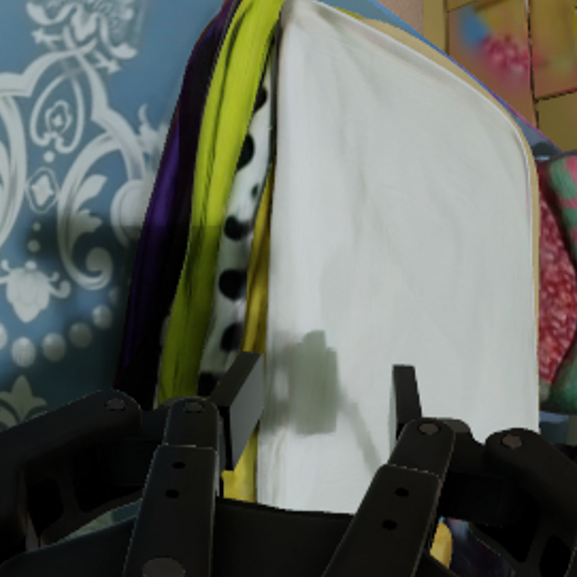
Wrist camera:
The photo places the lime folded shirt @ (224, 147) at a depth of 27 centimeters.
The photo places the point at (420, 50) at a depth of 32 centimeters.
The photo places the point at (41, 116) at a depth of 28 centimeters.
